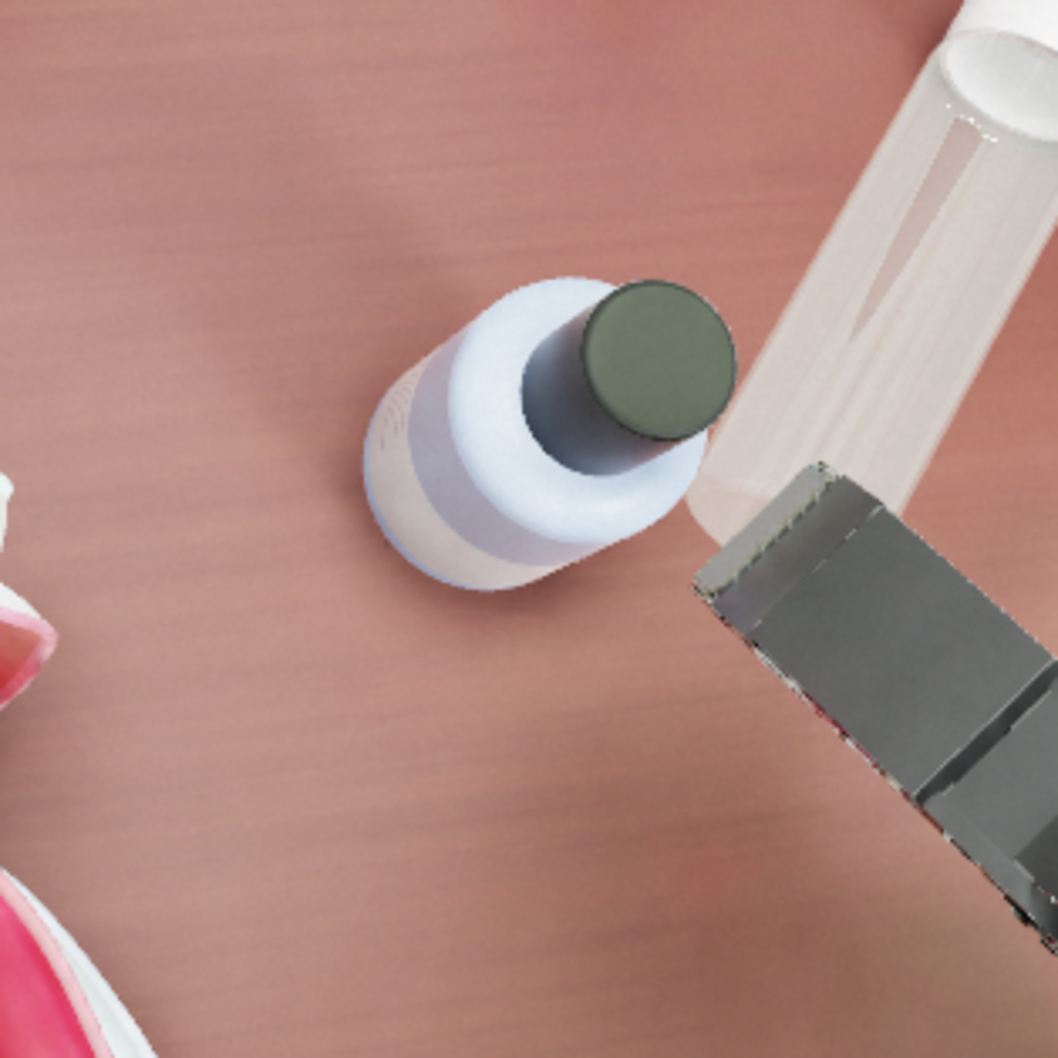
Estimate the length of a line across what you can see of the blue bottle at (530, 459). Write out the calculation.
Physical size: about 4.3 cm
Edge pixels: (453, 337), (589, 553)
Size in pixels = sqrt((589 - 453)^2 + (553 - 337)^2) = 255 px
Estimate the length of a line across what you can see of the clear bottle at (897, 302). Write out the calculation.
Physical size: about 3.6 cm
Edge pixels: (815, 255), (986, 353)
Size in pixels = sqrt((986 - 815)^2 + (353 - 255)^2) = 197 px
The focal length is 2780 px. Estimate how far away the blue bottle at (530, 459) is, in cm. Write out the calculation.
Depth = focal length * physical size / size in pixels = 2780 * 4.3 / 255 = 46.9 cm
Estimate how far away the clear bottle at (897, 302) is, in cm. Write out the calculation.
Depth = focal length * physical size / size in pixels = 2780 * 3.6 / 197 = 50.8 cm
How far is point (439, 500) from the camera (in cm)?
47.9
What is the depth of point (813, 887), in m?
0.514
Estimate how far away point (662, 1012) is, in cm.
50.1
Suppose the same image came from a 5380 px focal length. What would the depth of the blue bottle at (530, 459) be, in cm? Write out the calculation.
Depth = focal length * physical size / size in pixels = 5380 * 4.3 / 255 = 90.7 cm
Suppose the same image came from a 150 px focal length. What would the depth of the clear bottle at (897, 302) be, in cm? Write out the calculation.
Depth = focal length * physical size / size in pixels = 150 * 3.6 / 197 = 2.7 cm
